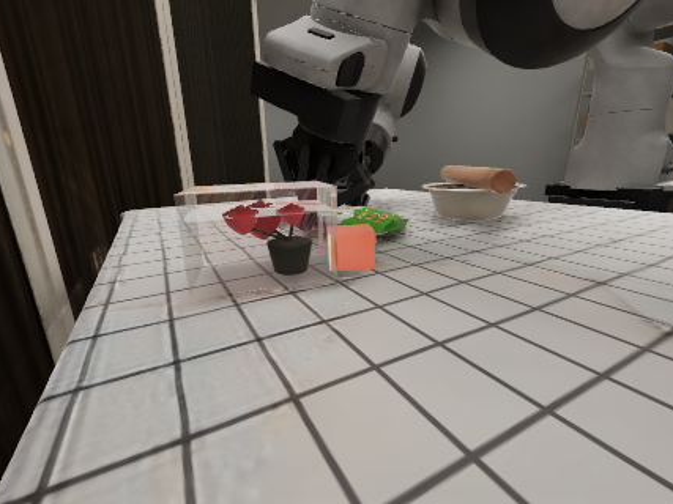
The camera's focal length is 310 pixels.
Question: Estimate the camera's range to the wooden stick at column 490, row 178.
Answer: ~0.357 meters

Question: Tell me how far into the scene the clear plastic box at column 276, row 249 sits, measured from the camera.
Answer: ~0.215 meters

Question: depth of the spot at pixel column 364, row 403
Answer: ~0.118 meters

Question: How far away from the viewer does the spot at pixel column 579, row 454 sit?
Answer: ~0.100 meters

Question: In this picture, how far from the camera is the spot at pixel column 386, row 405?
Answer: ~0.117 meters

